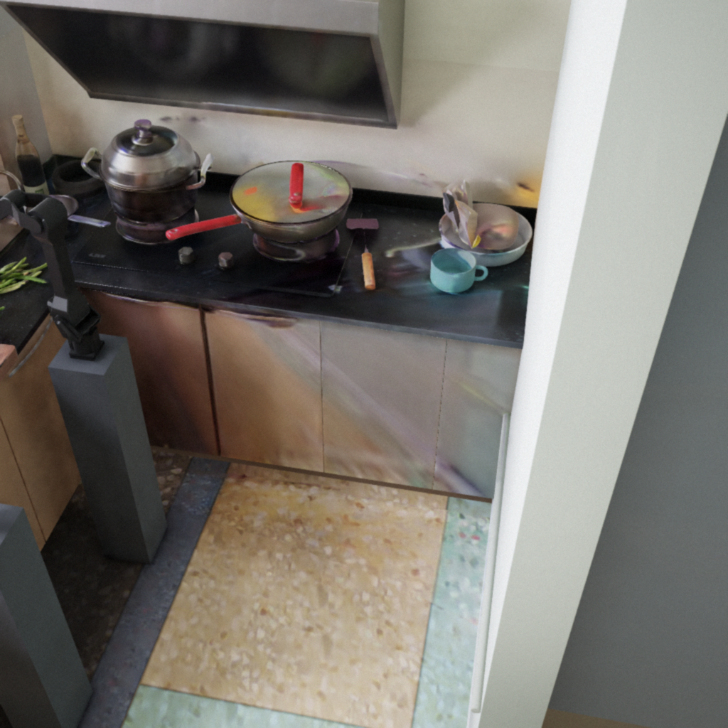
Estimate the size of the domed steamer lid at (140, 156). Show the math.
True size ≈ 22.9 cm
Endpoints: (108, 143), (190, 176)
Size in pixels = sqrt((190 - 108)^2 + (176 - 143)^2) = 88 px
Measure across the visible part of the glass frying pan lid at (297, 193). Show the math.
True size ≈ 32.6 cm
Endpoints: (229, 193), (352, 193)
Size in pixels = 352 - 229 = 123 px
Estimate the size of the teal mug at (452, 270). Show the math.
True size ≈ 14.7 cm
Endpoints: (430, 270), (487, 270)
Size in pixels = 487 - 430 = 57 px
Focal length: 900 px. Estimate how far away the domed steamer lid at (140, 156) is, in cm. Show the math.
Depth = focal length * true size / size in pixels = 900 * 22.9 / 88 = 234.2 cm
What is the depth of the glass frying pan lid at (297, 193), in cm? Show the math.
Depth = focal length * true size / size in pixels = 900 * 32.6 / 123 = 238.5 cm
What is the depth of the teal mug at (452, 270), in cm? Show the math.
Depth = focal length * true size / size in pixels = 900 * 14.7 / 57 = 232.1 cm
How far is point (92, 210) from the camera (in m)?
2.617
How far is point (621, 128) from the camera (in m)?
0.925
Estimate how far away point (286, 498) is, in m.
2.784
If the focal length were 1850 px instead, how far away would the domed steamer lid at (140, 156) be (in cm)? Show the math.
Depth = focal length * true size / size in pixels = 1850 * 22.9 / 88 = 481.4 cm
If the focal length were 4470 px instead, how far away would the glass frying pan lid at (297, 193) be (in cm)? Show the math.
Depth = focal length * true size / size in pixels = 4470 * 32.6 / 123 = 1184.7 cm
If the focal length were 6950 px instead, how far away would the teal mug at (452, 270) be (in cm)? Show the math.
Depth = focal length * true size / size in pixels = 6950 * 14.7 / 57 = 1792.4 cm
